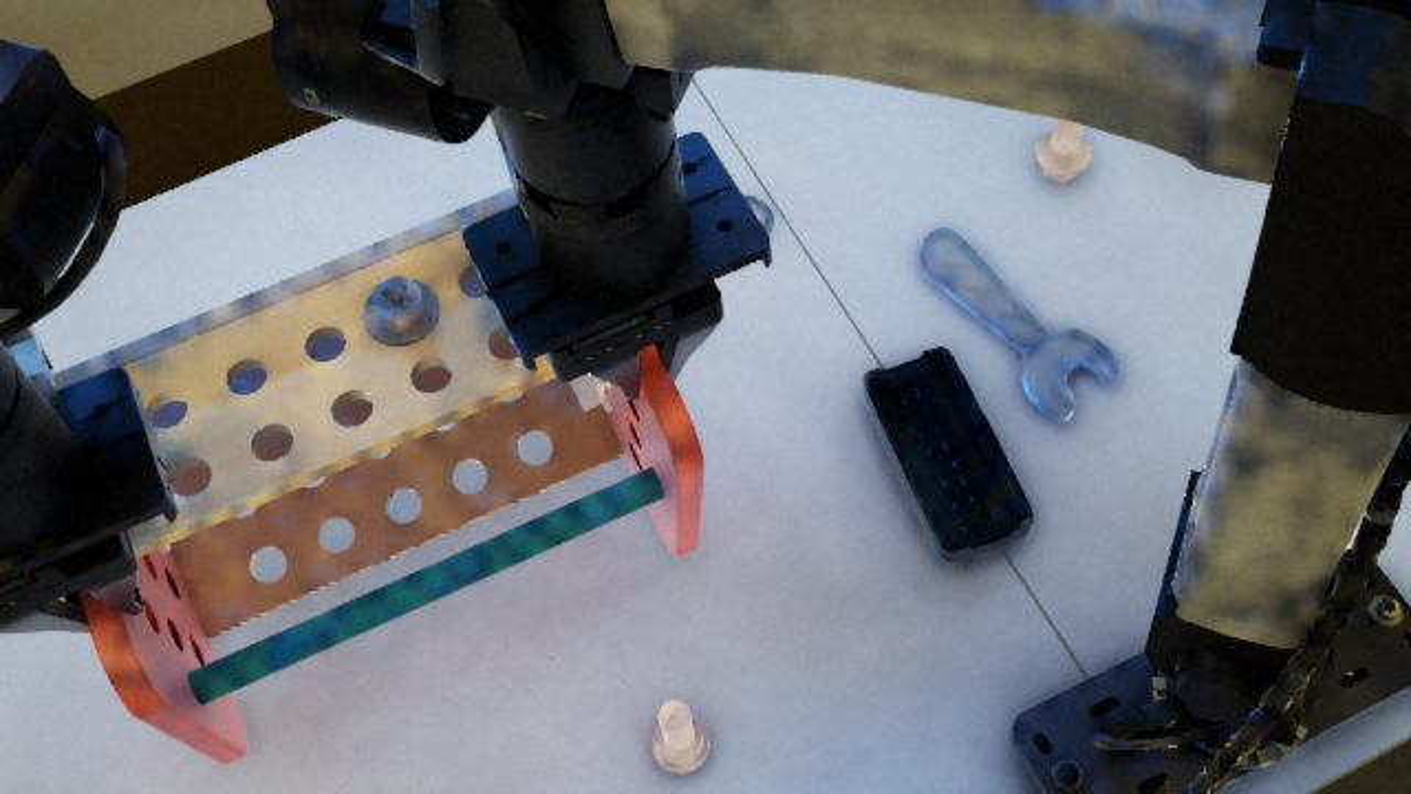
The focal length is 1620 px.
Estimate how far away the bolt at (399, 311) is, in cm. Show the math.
True size ~ 3.4 cm
Endpoints: (363, 304), (438, 320)
Size in pixels = sqrt((438 - 363)**2 + (320 - 304)**2) = 77 px
Distance = focal length * true size / size in pixels = 1620 * 3.4 / 77 = 71.5 cm
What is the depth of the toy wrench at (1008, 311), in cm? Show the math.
True size ~ 11.2 cm
Endpoints: (930, 233), (1069, 372)
Size in pixels = sqrt((1069 - 930)**2 + (372 - 233)**2) = 197 px
Distance = focal length * true size / size in pixels = 1620 * 11.2 / 197 = 92.1 cm
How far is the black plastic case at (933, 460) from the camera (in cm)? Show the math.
True size ~ 5.4 cm
Endpoints: (899, 478), (994, 431)
Size in pixels = sqrt((994 - 899)**2 + (478 - 431)**2) = 106 px
Distance = focal length * true size / size in pixels = 1620 * 5.4 / 106 = 82.5 cm
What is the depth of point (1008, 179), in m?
0.927
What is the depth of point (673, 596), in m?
0.815
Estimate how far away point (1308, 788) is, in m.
0.754
